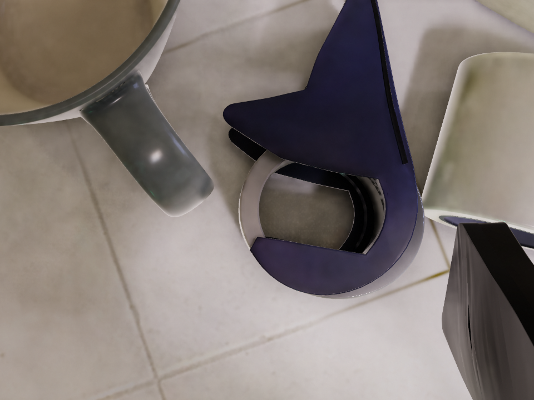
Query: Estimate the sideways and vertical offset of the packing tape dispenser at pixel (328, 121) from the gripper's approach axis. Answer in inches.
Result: Go 1.4 inches to the right and 0.7 inches down.
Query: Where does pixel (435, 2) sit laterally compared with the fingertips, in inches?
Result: Approximately 3.2 inches to the right.
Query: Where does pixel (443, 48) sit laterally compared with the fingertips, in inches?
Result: Approximately 3.3 inches to the right.
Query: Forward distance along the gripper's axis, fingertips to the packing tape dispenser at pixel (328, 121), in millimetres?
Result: Estimated 88 millimetres.
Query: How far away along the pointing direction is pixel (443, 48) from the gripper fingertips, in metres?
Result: Approximately 0.152 metres.
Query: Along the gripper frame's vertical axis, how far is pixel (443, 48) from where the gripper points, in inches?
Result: The TCP, moving up or down in the tool frame to center on pixel (443, 48), needs to go 0.6 inches down.
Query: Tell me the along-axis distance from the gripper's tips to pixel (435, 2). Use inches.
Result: 6.3 inches.
